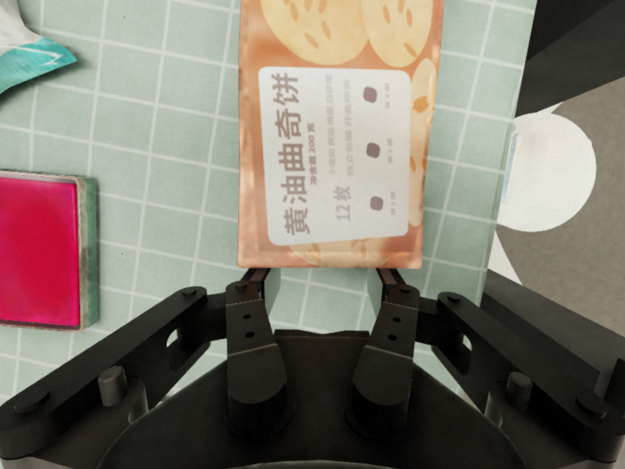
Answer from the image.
Along the tool axis, the flat red rectangular box at pixel x=45, y=271 sits beyond the tool tip by 2 inches.
To center on the flat red rectangular box at pixel x=45, y=271, the arm must translate left.
